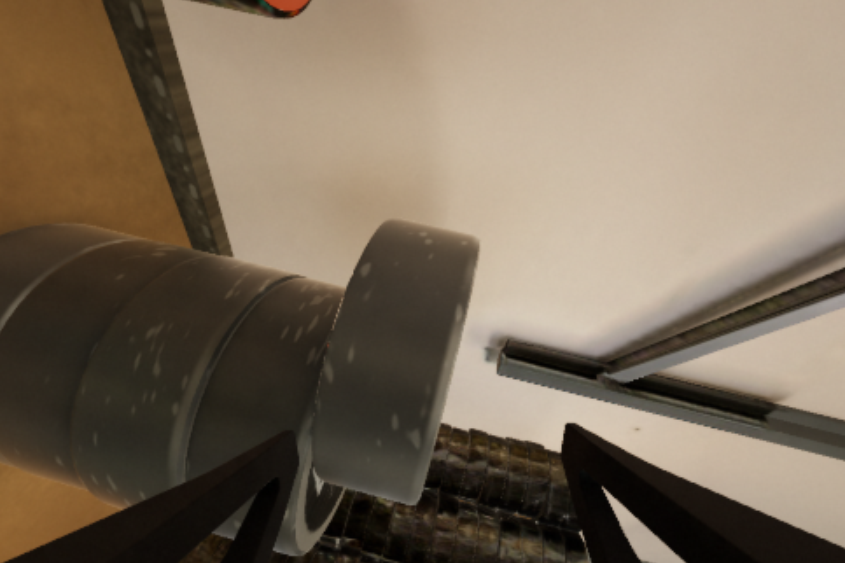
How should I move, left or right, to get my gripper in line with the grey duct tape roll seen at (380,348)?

Left.

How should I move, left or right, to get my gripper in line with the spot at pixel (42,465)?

Left.

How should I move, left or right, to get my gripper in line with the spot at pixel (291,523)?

Left.

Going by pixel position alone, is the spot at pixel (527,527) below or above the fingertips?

The spot at pixel (527,527) appears below the fingertips in the image.

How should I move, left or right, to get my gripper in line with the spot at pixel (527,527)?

Right.

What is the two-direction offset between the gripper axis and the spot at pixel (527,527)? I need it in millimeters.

It's 87 millimeters to the right and 218 millimeters down in the gripper's frame.

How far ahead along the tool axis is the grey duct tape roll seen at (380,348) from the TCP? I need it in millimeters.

25 millimeters along the approach axis.

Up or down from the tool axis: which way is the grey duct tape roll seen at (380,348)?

It's up in the gripper's frame.

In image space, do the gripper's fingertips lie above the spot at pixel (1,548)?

Yes.

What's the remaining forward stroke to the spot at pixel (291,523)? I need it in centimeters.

1.3 centimeters.

